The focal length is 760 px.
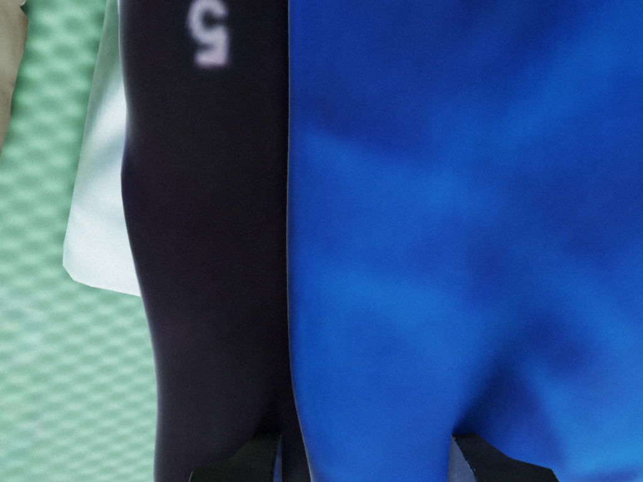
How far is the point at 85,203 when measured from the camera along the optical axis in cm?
16.9

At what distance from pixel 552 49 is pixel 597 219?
0.100 ft

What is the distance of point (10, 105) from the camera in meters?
0.166

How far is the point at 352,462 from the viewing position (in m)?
0.130

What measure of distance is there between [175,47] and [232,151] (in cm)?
1.8

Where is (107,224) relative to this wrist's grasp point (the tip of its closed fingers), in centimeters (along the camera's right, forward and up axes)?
(-5.5, 1.5, 4.0)

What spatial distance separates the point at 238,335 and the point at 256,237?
0.017 metres

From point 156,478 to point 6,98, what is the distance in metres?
0.086

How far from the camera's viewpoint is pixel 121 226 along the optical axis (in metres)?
0.166

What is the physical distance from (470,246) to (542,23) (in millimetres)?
36

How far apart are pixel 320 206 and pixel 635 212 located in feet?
0.185

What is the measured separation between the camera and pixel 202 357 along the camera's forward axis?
5.09 inches

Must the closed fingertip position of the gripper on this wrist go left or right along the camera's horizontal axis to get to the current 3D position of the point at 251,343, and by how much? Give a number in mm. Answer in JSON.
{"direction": "left", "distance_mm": 20}

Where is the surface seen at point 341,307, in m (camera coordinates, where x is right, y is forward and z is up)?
(0.003, 0.120, -0.010)

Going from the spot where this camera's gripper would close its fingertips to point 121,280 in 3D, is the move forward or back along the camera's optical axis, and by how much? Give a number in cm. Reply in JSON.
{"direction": "forward", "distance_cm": 2.2}

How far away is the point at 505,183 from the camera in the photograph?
0.397 feet

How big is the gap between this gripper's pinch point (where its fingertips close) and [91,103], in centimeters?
9.0

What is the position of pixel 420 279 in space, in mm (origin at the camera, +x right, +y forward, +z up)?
(16, 123, -6)

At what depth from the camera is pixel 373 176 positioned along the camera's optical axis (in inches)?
4.61

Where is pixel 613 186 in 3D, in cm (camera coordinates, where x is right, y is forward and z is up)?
(4.8, 12.6, 0.9)

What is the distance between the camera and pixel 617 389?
5.85 inches

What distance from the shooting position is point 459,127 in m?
0.118
